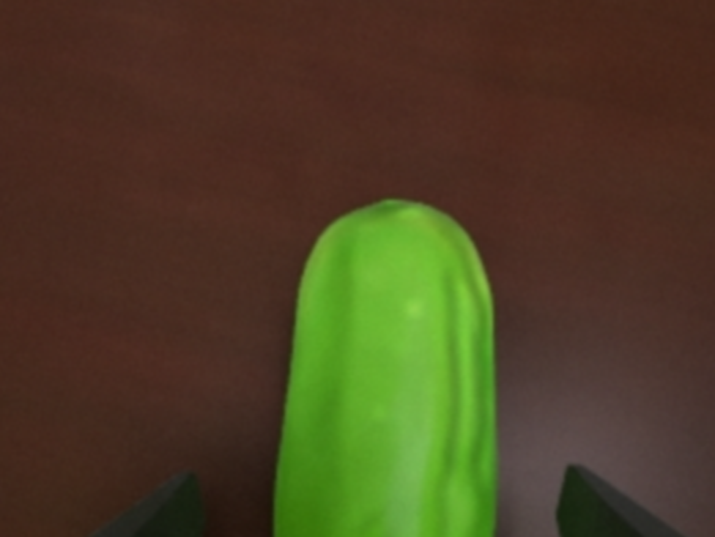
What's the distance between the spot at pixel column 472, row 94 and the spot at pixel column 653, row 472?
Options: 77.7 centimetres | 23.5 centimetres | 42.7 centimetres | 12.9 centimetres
12.9 centimetres
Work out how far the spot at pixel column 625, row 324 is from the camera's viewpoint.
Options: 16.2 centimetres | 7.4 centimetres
16.2 centimetres
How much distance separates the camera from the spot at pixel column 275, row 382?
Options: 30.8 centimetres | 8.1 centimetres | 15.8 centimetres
15.8 centimetres
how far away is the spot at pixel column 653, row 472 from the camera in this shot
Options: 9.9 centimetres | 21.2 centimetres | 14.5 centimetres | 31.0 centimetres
14.5 centimetres
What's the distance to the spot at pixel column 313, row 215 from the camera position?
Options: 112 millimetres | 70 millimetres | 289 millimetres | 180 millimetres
180 millimetres
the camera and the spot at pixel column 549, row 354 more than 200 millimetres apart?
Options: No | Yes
No
